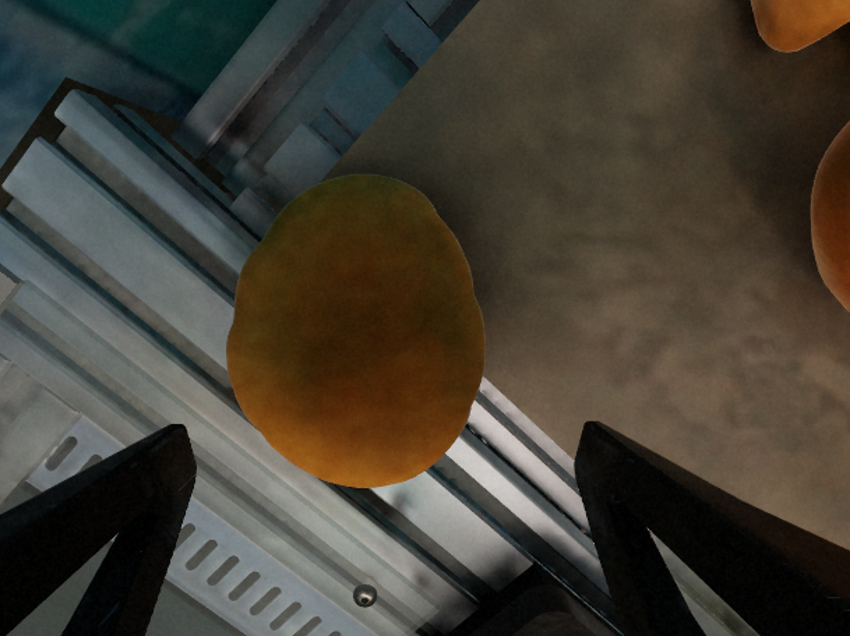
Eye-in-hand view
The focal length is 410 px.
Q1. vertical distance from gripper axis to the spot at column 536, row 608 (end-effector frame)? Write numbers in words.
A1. Eight centimetres down

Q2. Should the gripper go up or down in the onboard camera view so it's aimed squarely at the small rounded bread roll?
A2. Up

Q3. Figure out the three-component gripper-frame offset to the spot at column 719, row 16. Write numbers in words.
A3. Ten centimetres right, nine centimetres up, seven centimetres forward

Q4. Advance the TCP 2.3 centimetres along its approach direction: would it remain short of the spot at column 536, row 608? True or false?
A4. False

